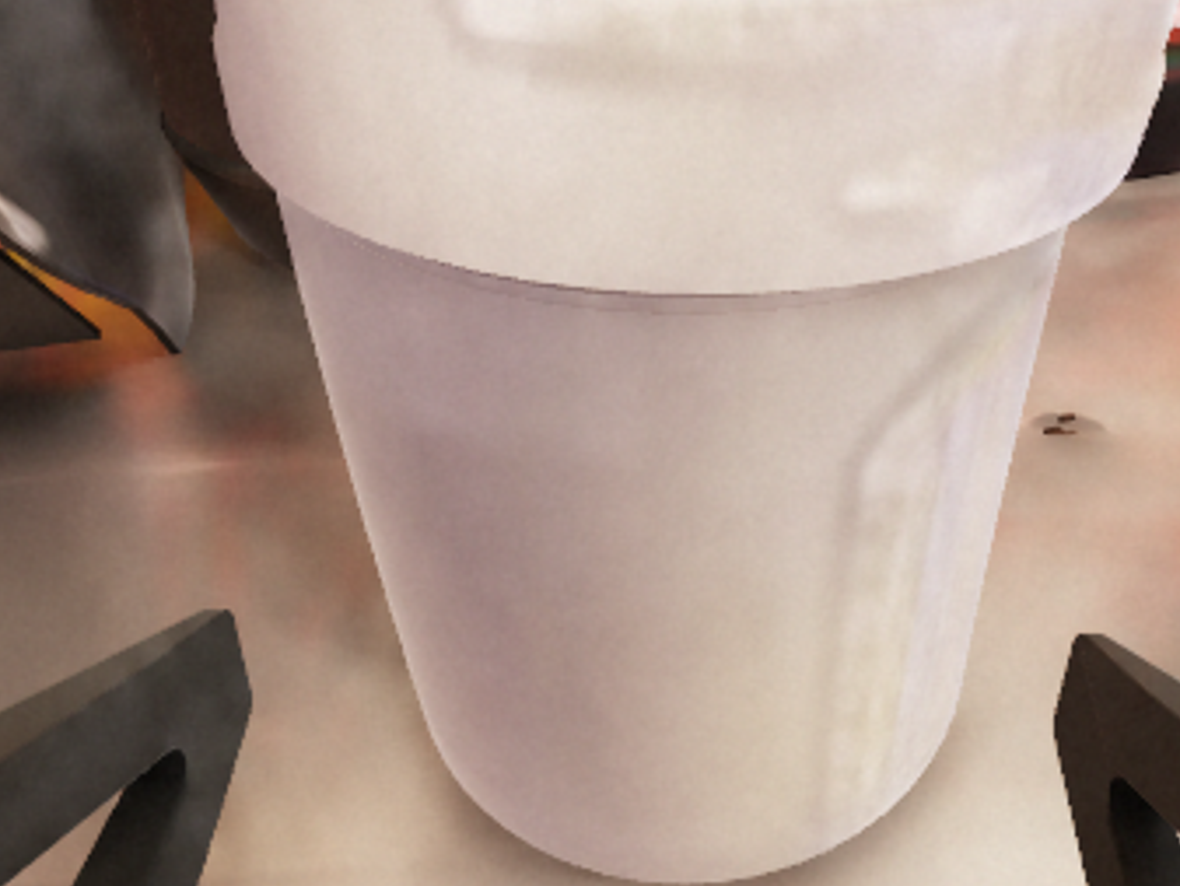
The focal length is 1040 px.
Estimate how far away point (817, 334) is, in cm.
11.1
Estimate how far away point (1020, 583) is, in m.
0.23
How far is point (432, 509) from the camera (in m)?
0.13
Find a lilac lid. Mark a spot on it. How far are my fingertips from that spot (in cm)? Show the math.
Where the fingertips would meet: at (651, 667), depth ≈ 11.4 cm
Lilac lid: at (491, 99), depth ≈ 9.6 cm
Forward = object depth − fingertip depth = 9.6 − 11.4 = -1.8 cm
Right of the fingertips ≈ -1.4 cm
Down from the fingertips ≈ -5.7 cm
Distance = √(forward² + right² + down²) = √((-1.8)² + (-1.4)² + (-5.7)²) = 6.1 cm
